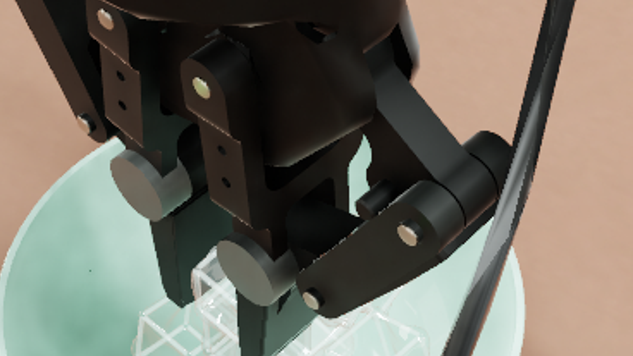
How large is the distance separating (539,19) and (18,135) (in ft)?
0.651

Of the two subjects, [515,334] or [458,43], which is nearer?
[515,334]

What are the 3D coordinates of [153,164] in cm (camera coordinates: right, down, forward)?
(-3.6, -0.3, 29.1)

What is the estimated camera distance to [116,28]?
0.820ft

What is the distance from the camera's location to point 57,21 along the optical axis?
28.7cm

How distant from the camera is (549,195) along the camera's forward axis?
0.437 m

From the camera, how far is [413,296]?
0.385 metres

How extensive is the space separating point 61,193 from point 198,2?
0.534 feet

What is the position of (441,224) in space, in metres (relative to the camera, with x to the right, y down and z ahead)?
(0.022, 0.008, 0.225)

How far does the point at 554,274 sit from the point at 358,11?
0.219 meters

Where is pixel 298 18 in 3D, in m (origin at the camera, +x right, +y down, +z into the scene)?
(-0.003, -0.026, 0.211)

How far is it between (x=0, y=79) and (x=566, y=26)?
0.288m

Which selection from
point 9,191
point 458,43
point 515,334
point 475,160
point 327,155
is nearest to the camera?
point 475,160

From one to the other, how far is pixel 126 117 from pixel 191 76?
0.131 feet

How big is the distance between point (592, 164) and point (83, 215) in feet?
0.591

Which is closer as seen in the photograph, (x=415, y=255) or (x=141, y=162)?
(x=415, y=255)

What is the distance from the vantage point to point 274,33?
8.96 inches

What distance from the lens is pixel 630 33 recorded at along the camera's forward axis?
0.492m

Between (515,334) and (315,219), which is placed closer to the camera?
(315,219)

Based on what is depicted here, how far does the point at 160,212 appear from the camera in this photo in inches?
11.63

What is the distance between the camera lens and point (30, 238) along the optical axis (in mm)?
347

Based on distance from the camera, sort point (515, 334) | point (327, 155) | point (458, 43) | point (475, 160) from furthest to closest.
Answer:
point (458, 43) → point (515, 334) → point (327, 155) → point (475, 160)

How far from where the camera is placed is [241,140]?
245 mm
